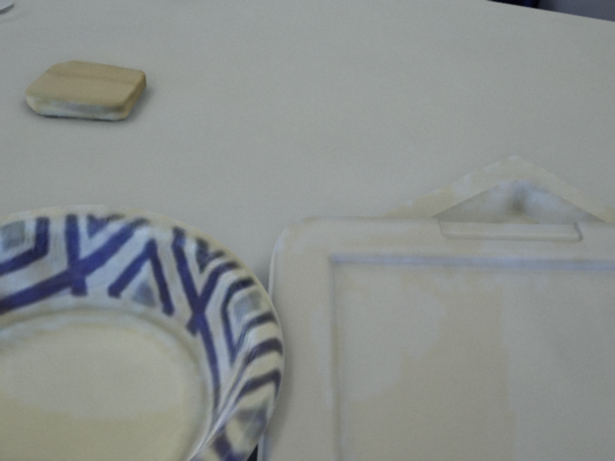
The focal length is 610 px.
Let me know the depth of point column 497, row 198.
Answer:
About 316 mm.
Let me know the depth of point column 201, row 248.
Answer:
About 237 mm.
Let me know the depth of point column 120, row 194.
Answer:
About 332 mm.
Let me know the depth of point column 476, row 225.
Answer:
About 269 mm.
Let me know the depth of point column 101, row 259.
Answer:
About 250 mm.
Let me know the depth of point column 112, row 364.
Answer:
About 237 mm.
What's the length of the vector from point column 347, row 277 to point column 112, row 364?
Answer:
About 98 mm.
